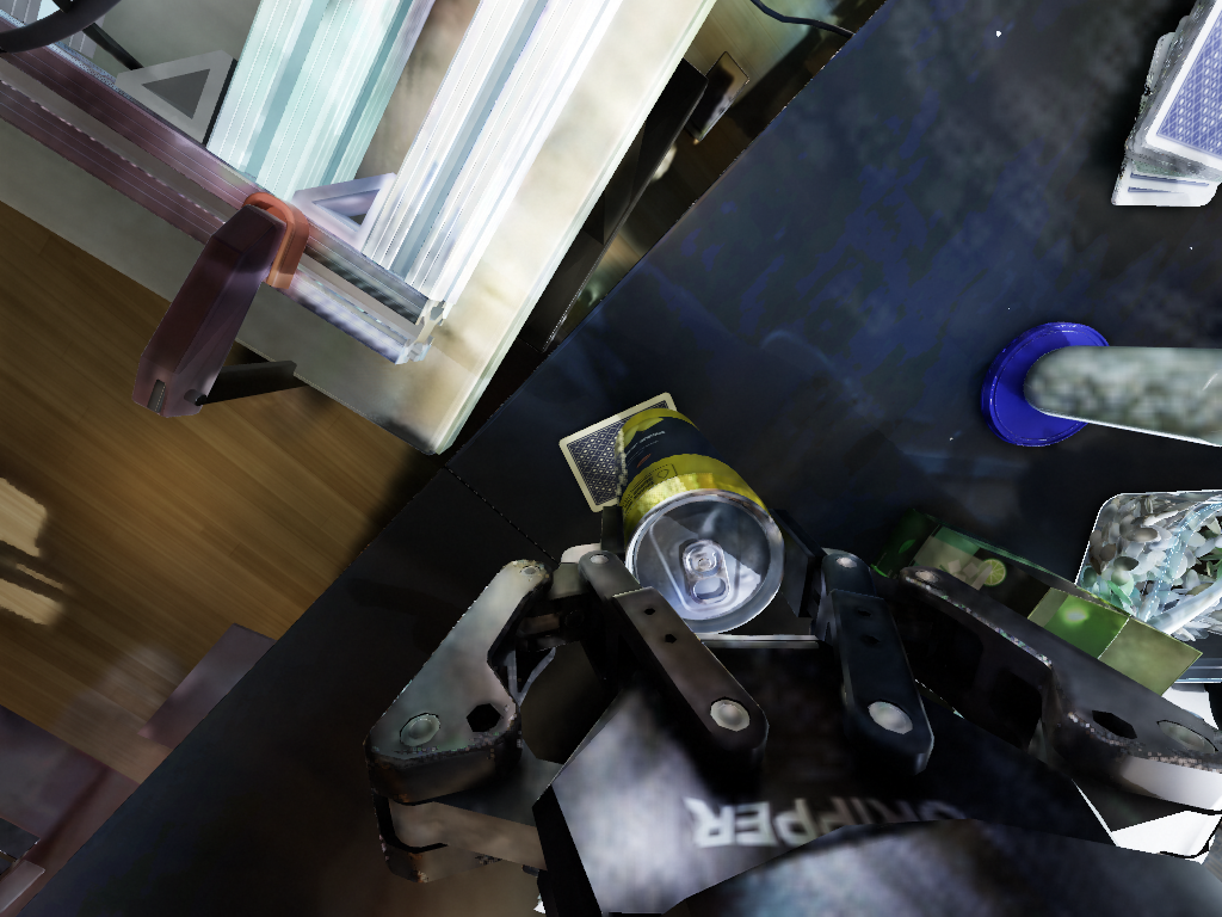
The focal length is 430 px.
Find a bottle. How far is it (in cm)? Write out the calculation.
Pixel: (1109, 387)
Edges: (1122, 428), (1124, 346)
Span in the image = √((1124 - 1122)² + (428 - 346)²) = 82 px
True span ≈ 4.9 cm
Distance from the camera = focal length × true span / span in the image = 430 × 4.9 / 82 = 25.7 cm
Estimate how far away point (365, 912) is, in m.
0.456
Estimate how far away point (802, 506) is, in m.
0.337
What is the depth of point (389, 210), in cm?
19.9
